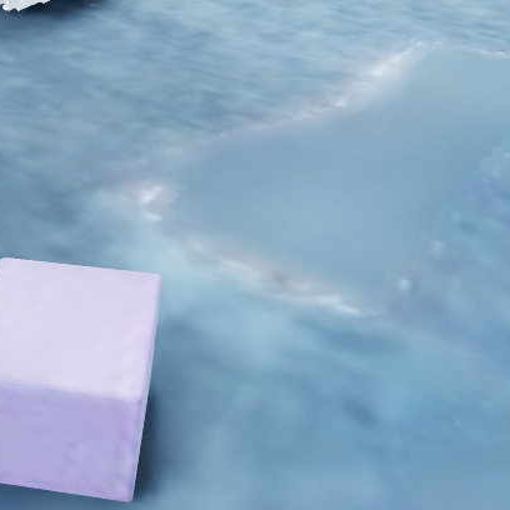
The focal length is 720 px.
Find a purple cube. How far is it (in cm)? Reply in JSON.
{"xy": [15, 386], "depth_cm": 13.6}
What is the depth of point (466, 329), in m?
0.211
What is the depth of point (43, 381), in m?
0.135
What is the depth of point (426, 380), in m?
0.193
